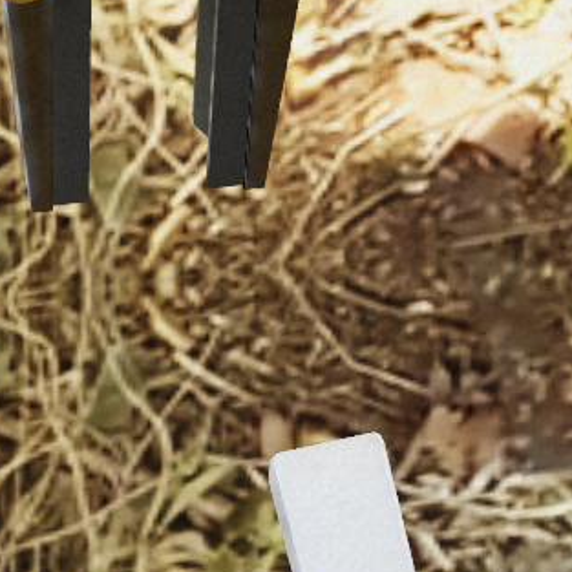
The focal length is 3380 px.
The spot at pixel x=209, y=101 — depth, in cm? Round it. -> Roughly 70 cm
distance from camera to the spot at pixel x=262, y=61, in cm? Round it. -> Roughly 67 cm
What's the distance to the spot at pixel x=247, y=2 from the camera position, in cm? Round it. -> Roughly 65 cm
